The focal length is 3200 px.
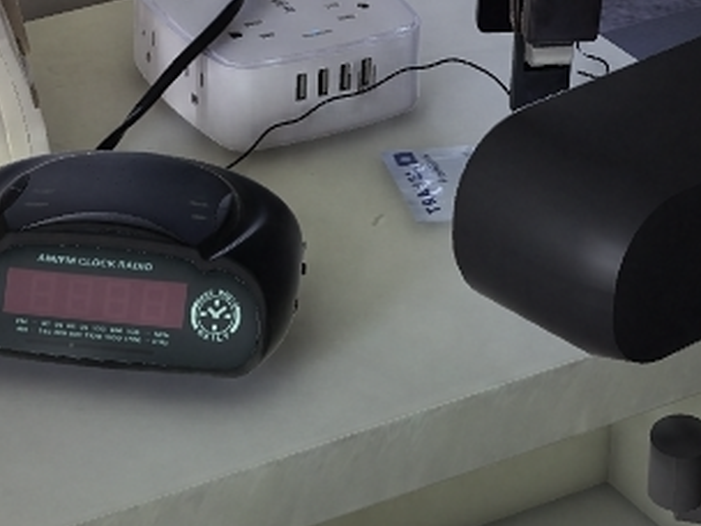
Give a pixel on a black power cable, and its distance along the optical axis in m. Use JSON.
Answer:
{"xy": [157, 93], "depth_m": 1.311}

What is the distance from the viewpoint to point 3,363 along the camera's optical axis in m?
1.199

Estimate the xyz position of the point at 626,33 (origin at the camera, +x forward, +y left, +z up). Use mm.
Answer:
(2941, -253, 210)

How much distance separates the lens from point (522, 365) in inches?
47.44

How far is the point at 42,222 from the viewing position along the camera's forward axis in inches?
46.77

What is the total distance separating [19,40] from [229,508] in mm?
271

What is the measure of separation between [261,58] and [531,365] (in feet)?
0.661

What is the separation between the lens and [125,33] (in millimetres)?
1436

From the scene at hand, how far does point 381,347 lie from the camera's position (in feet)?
3.984

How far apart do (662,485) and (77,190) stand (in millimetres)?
627

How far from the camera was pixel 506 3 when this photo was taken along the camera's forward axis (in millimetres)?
1292

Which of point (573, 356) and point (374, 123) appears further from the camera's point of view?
point (374, 123)

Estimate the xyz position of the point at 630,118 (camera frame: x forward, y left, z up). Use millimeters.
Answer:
(455, -40, 20)

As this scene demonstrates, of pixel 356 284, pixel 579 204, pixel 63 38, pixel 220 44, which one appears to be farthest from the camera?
pixel 63 38

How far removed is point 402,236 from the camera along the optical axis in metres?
1.286

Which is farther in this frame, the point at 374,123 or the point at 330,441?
the point at 374,123

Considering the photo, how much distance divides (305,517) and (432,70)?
11.96 inches

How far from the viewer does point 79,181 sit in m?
1.215
